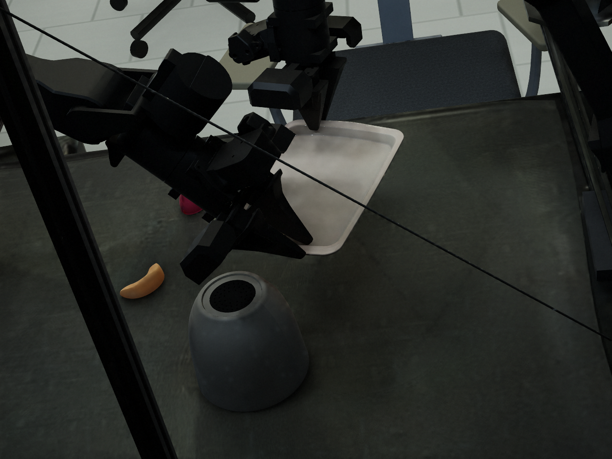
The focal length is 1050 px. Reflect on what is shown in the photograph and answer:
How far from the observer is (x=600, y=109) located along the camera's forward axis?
109.7cm

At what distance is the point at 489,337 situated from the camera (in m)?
1.130

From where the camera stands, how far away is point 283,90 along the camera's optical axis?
3.625 ft

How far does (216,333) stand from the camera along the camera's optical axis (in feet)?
3.469

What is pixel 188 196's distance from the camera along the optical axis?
3.369ft

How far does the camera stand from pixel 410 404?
1076mm

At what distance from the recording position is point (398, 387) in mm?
1096

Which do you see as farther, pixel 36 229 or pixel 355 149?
pixel 36 229

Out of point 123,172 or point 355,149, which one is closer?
point 355,149

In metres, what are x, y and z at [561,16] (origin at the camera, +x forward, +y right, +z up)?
(1.042, 0.253, 0.211)

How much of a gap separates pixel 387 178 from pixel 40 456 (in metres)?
0.561

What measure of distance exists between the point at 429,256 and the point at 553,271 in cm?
14.5

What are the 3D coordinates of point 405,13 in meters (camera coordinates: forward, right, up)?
(2.350, 0.222, 0.484)

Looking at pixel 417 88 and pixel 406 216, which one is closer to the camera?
pixel 406 216

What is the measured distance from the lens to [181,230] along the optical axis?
135.9 cm

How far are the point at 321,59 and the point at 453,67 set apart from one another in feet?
3.430

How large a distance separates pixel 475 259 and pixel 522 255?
55 mm

